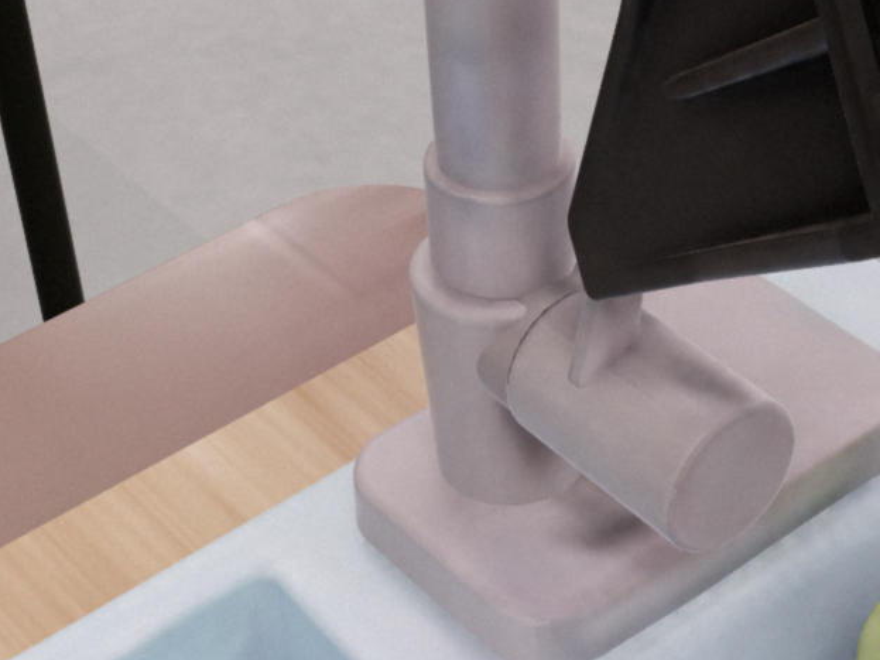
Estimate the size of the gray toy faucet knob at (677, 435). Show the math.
True size ≈ 4.2 cm
Opposite edges: (536, 322), (767, 507)
Apparent size = √((767 - 536)² + (507 - 322)²) = 296 px
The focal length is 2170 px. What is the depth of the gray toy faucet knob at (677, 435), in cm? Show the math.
Distance from the camera = focal length × true size / apparent size = 2170 × 4.2 / 296 = 30.8 cm
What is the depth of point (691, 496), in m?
0.29
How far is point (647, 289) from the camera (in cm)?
28.0
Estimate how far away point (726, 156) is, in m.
0.26
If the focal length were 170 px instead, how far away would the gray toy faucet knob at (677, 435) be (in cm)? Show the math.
Distance from the camera = focal length × true size / apparent size = 170 × 4.2 / 296 = 2.4 cm
